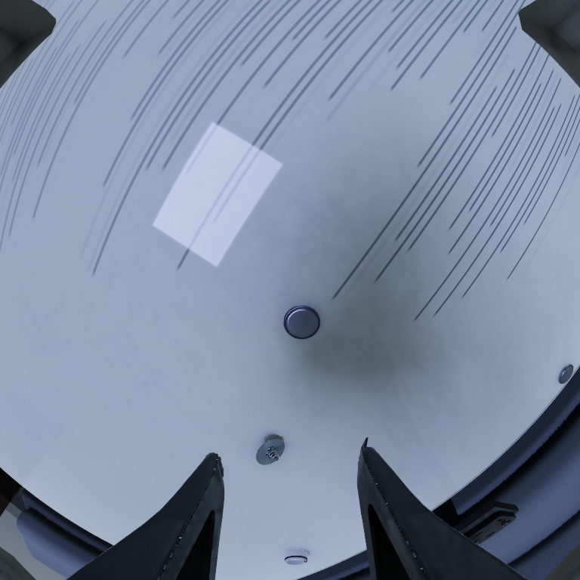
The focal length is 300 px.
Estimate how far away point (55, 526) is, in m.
0.629
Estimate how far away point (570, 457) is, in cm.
35.0
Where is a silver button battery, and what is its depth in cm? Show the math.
Location: (297, 320)
Opposite edges: (283, 321), (320, 321)
Size in pixels = 320 - 283 = 37 px
Actual size: about 2.0 cm
Distance from the camera = focal length * actual size / size in pixels = 300 * 2.0 / 37 = 16.2 cm
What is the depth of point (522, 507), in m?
0.379
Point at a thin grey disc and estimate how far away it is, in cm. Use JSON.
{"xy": [266, 457], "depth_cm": 18.3}
